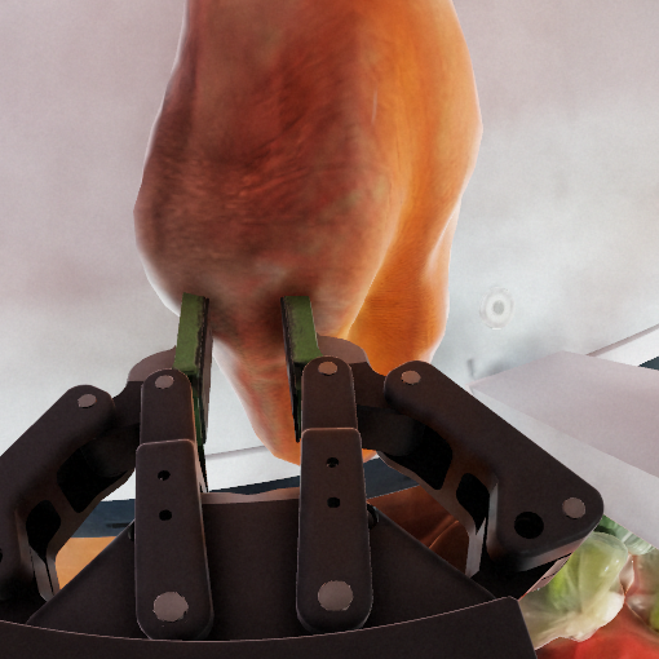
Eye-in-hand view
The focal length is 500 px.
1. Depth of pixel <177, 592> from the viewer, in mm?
about 72 mm
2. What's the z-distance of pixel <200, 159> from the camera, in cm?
about 14.6 cm
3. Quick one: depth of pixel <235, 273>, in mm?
about 141 mm
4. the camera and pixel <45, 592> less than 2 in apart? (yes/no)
no
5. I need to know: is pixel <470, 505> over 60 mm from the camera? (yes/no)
yes
